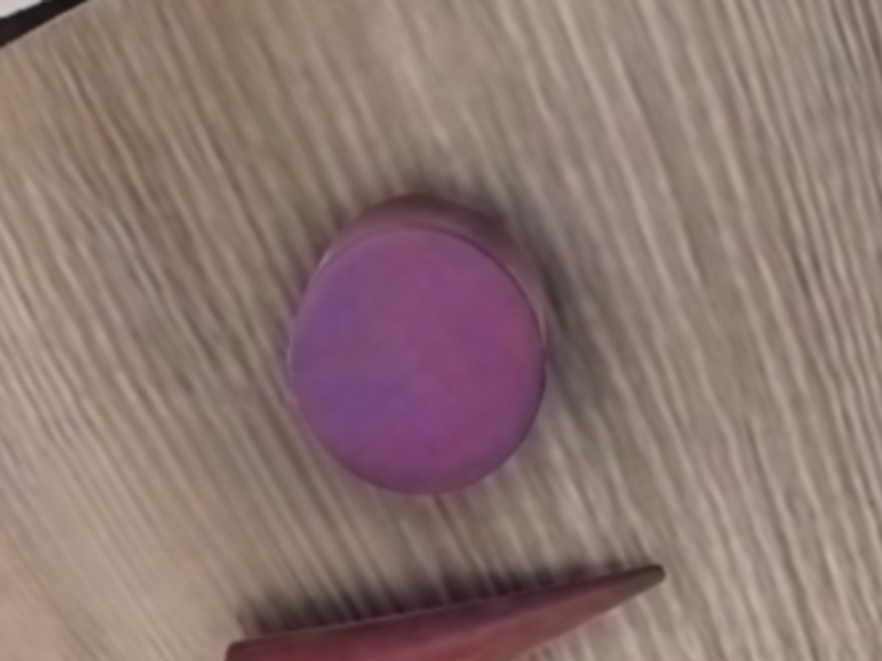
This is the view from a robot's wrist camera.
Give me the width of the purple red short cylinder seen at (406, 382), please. 0.036 metres
